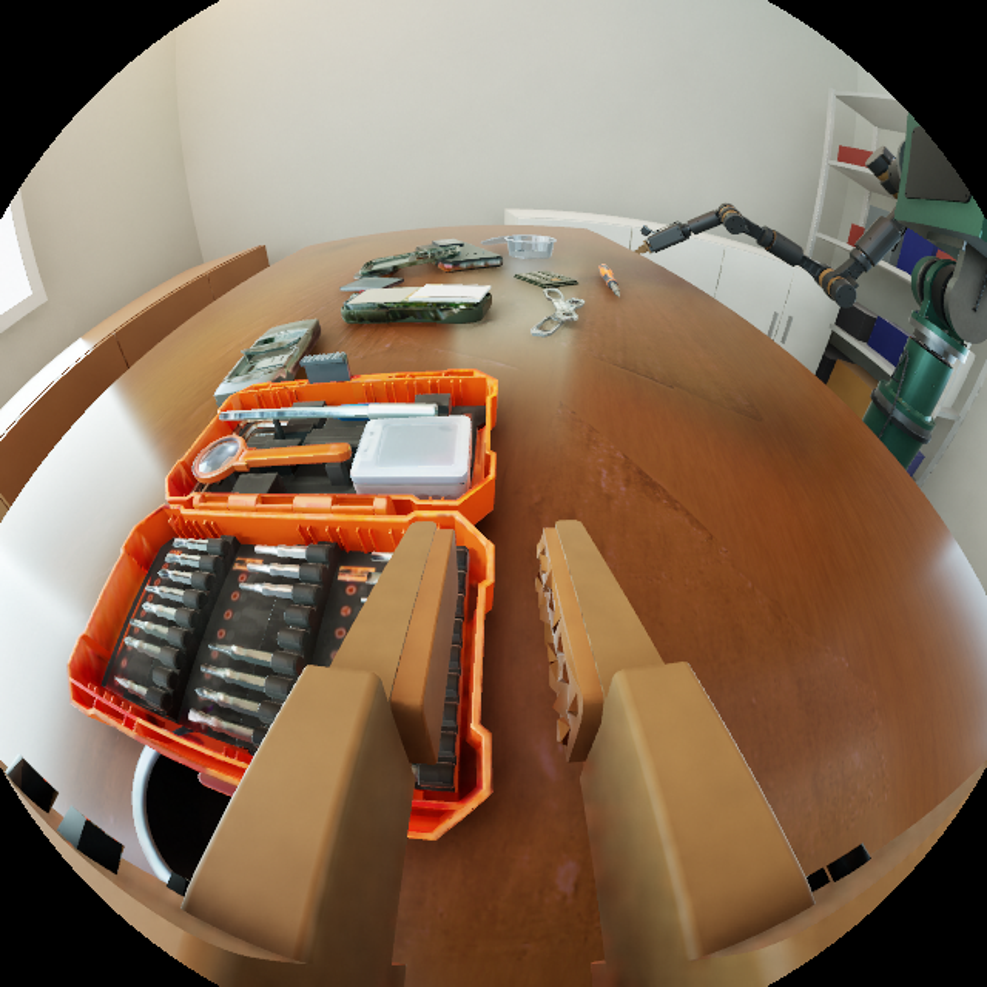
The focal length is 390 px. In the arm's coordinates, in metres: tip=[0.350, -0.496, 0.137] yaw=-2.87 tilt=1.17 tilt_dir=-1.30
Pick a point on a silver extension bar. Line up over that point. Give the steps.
Silver extension bar: pixel (398, 412)
Where the gripper would land: (496, 662)
Offset right in the image ≈ -0.037 m
Offset up in the image ≈ 0.086 m
Image right, in the arm's axes = (cos(yaw), sin(yaw)) = (cos(-2.87), sin(-2.87)) = (-0.963, -0.268)
Image up, in the arm's axes = (-sin(yaw), cos(yaw)) = (0.268, -0.963)
Move = offset right × image right + offset up × image up = -0.037 × (-0.963, -0.268) + 0.086 × (0.268, -0.963) = (0.059, -0.073) m
Target = tip + move = (0.350, -0.496) + (0.059, -0.073) = (0.409, -0.569) m
Length of the move = √(0.059² + (-0.073)²) = 0.094 m
Lined up before the move (within 0.02 m)? 0.094 ≥ 0.02, so no
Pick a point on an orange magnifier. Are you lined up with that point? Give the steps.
Orange magnifier: pixel (227, 457)
Where the gripper would land: (496, 662)
Offset right in the image ≈ -0.112 m
Offset up in the image ≈ 0.070 m
Image right, in the arm's axes = (cos(yaw), sin(yaw)) = (cos(-2.87), sin(-2.87)) = (-0.963, -0.268)
Image up, in the arm's axes = (-sin(yaw), cos(yaw)) = (0.268, -0.963)
Move = offset right × image right + offset up × image up = -0.112 × (-0.963, -0.268) + 0.070 × (0.268, -0.963) = (0.127, -0.037) m
Target = tip + move = (0.350, -0.496) + (0.127, -0.037) = (0.477, -0.533) m
Length of the move = √(0.127² + (-0.037)²) = 0.132 m
Lined up (within 0.02 m)? 0.132 ≥ 0.02, so no
